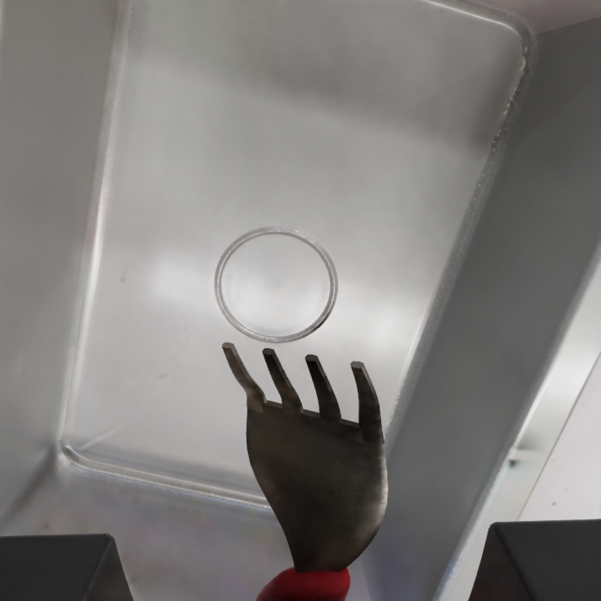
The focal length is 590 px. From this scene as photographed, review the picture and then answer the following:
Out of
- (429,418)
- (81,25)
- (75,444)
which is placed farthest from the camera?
(75,444)

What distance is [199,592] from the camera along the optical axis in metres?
0.222

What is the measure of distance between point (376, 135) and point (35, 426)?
167 mm

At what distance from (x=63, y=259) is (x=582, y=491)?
187 mm

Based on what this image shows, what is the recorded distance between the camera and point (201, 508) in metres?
0.257

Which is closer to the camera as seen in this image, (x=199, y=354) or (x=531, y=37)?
(x=531, y=37)

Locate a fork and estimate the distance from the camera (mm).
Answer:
(343,487), 110 mm

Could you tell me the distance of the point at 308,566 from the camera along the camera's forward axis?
117 millimetres

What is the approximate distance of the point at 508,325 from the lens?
0.609 ft

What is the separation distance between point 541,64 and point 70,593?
20.7cm

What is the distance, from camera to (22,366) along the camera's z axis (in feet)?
0.644

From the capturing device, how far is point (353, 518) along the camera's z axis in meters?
0.111

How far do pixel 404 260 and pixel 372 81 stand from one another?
0.066 meters

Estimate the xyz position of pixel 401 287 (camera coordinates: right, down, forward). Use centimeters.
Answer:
(4.0, -0.5, 22.9)

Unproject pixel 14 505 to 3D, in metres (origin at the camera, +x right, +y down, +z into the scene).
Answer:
(-0.108, 0.078, 0.222)

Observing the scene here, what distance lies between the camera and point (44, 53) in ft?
0.511

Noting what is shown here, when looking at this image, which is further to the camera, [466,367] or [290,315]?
[290,315]

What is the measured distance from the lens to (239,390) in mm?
245
